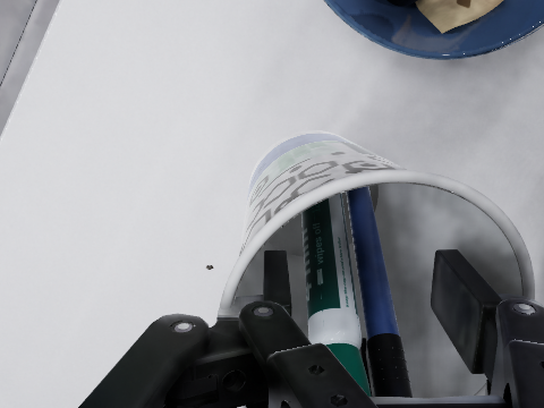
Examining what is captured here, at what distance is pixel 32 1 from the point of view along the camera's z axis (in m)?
1.05

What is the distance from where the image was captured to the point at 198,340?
0.11 metres

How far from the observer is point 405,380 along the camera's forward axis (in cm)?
15.9

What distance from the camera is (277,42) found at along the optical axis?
12.41 inches

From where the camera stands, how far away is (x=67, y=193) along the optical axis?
1.092ft

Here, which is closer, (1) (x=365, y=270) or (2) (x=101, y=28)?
(1) (x=365, y=270)

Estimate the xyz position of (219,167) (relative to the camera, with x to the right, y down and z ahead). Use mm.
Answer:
(-34, -24, 338)

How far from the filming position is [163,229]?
348mm

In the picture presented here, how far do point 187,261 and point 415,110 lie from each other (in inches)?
7.23

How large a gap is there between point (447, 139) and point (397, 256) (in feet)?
0.53

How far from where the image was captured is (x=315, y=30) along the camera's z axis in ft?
1.03

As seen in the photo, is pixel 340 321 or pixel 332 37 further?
pixel 332 37

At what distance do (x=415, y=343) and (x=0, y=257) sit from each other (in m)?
0.28

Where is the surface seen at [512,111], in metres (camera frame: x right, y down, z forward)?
(0.163, -0.062, 0.347)

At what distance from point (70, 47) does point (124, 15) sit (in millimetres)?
36

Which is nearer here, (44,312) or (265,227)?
(265,227)

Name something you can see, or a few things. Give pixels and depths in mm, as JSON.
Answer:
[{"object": "blue pen", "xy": [374, 277], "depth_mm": 183}, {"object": "green marker", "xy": [326, 313], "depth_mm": 166}]

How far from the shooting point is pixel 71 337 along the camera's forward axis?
36.9 centimetres
